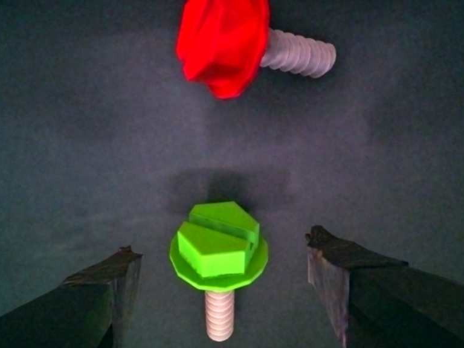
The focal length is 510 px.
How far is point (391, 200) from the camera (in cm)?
19.4
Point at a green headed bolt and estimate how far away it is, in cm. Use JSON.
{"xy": [201, 258], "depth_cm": 16.0}
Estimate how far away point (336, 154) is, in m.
0.184
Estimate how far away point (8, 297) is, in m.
0.200
